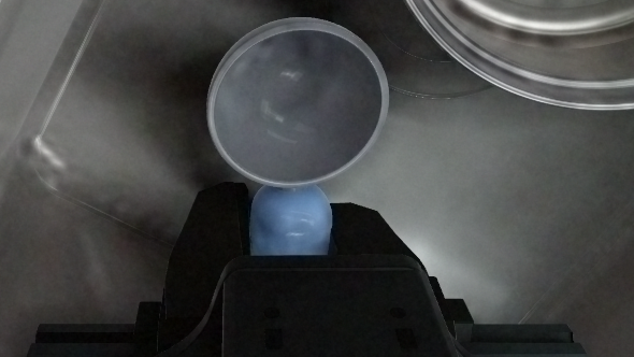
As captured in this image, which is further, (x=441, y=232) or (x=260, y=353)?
(x=441, y=232)

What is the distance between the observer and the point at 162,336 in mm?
127

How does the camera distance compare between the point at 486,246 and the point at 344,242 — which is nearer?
the point at 344,242

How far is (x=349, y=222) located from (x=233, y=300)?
0.071 m

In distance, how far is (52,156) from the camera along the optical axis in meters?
0.183

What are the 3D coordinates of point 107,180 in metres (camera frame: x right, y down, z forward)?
(-0.054, 0.001, 0.188)

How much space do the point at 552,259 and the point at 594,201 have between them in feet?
0.063

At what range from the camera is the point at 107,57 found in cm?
17.3

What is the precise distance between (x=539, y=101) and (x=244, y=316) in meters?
0.086

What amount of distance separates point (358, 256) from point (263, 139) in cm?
6.0

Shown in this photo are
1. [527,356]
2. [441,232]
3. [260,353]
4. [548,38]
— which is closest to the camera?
[260,353]

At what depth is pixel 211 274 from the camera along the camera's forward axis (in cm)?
13.9

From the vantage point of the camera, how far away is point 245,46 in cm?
14.0

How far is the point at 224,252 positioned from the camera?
0.479 feet

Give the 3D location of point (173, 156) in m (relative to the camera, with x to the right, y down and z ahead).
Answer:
(-0.036, -0.006, 0.187)

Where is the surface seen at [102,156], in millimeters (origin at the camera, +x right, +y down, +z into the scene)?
(-54, -5, 185)

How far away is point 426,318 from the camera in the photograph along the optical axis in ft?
0.321

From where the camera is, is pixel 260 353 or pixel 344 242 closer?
pixel 260 353

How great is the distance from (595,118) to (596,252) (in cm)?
3.9

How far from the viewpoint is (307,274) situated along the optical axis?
0.105 meters

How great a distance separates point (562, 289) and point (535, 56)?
0.247 feet

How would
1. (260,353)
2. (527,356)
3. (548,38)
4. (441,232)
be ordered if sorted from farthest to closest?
(441,232)
(548,38)
(527,356)
(260,353)

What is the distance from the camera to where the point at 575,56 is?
172mm
